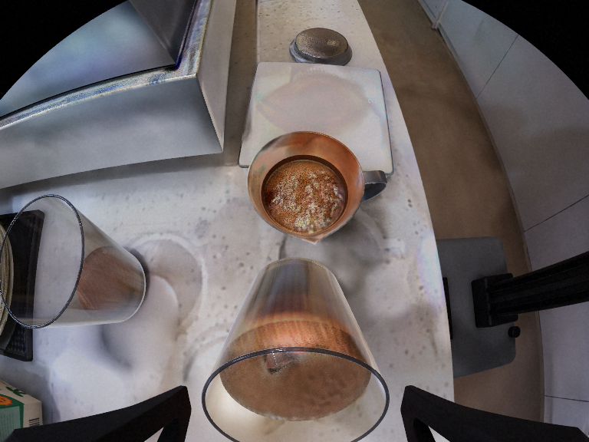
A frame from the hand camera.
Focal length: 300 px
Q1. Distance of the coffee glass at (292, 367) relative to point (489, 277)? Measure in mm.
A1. About 900 millimetres

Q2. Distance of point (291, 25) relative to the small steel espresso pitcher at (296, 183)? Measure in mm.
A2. About 240 millimetres

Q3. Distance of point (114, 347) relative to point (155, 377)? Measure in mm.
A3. About 42 millimetres

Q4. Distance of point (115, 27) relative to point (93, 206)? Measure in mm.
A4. About 181 millimetres

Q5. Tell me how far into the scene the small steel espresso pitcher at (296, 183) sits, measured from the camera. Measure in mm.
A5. About 209 millimetres

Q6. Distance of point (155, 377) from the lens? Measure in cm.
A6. About 19.0 centimetres

